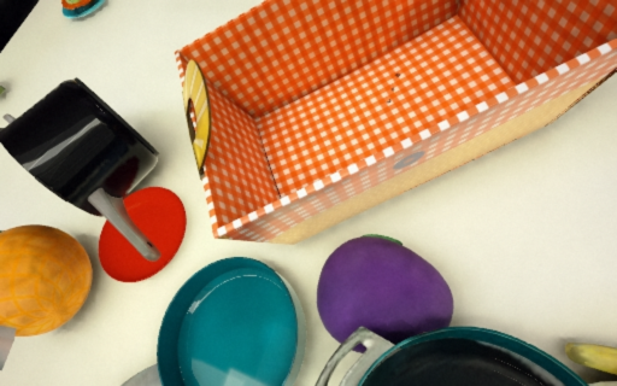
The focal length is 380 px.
sensor-to-black saucepan at (x=60, y=135) distance (cm): 31.4
measured depth of the surface at (x=327, y=356) (cm): 26.7
the yellow plush banana at (x=603, y=362) or the surface at (x=442, y=85) in front: yellow plush banana at (x=603, y=362)
distance from camera to the surface at (x=56, y=320) (cm): 31.7
viewer distance to the surface at (x=212, y=244) (cm): 33.8
